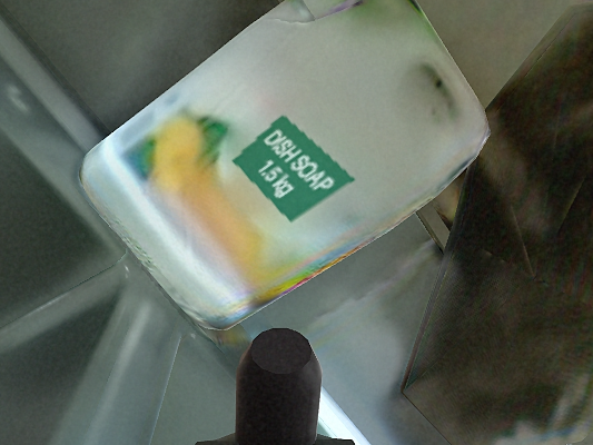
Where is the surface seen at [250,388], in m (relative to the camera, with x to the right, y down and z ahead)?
(-0.012, 0.042, 0.171)

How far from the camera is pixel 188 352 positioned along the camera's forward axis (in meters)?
0.464

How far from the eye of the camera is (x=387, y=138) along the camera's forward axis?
393 millimetres

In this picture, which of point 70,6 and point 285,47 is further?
point 70,6

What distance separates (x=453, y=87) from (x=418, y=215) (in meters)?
0.130

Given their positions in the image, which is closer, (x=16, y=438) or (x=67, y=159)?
(x=16, y=438)

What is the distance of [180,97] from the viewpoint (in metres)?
0.395

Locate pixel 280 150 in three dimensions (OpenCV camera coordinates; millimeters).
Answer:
(-9, -42, 396)

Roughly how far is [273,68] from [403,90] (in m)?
0.076

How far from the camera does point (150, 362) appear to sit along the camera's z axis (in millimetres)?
399

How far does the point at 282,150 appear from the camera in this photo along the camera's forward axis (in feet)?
1.298

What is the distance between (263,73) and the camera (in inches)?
14.96

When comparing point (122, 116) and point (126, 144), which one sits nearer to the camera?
point (126, 144)

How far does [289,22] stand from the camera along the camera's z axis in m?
0.375

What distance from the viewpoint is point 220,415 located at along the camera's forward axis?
490mm

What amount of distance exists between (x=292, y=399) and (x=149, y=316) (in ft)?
0.878

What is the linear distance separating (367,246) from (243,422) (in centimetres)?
34.2

